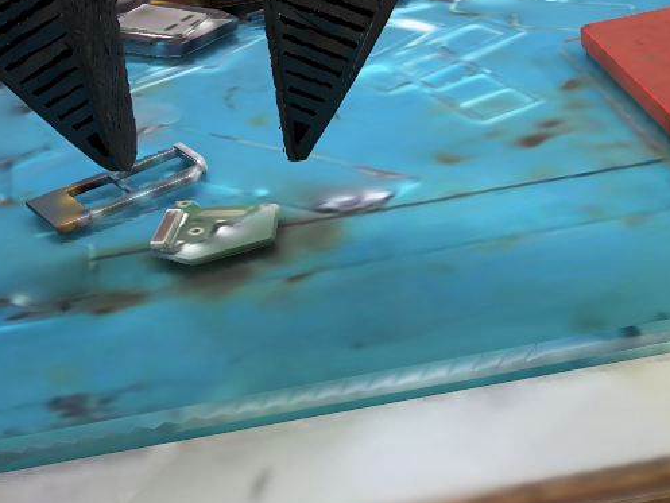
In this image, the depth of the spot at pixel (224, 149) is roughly 14.6in.
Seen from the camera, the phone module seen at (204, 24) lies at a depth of 16.4in.
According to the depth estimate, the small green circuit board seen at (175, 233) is 13.1in from the camera.
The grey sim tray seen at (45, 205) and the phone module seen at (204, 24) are 3.3in apart.
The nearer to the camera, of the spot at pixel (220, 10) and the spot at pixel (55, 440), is the spot at pixel (55, 440).
